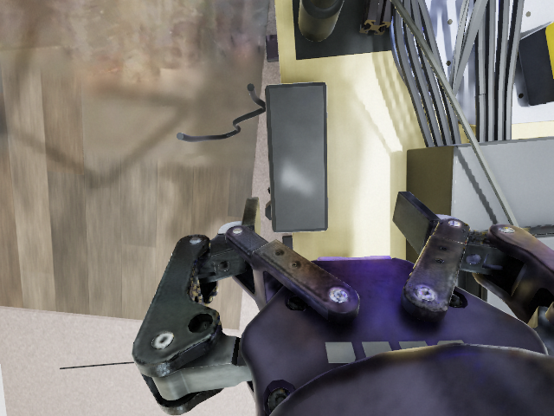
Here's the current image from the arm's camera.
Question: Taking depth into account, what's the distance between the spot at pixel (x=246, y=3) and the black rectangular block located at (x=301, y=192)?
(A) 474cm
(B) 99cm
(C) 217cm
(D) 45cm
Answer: B

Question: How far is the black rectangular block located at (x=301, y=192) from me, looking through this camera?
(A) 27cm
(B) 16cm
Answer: A

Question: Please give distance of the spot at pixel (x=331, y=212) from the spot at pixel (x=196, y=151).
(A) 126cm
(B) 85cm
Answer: B

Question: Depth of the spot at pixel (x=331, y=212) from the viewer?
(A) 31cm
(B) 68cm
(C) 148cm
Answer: A

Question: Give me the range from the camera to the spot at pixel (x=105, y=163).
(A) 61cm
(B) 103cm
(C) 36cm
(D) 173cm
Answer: B

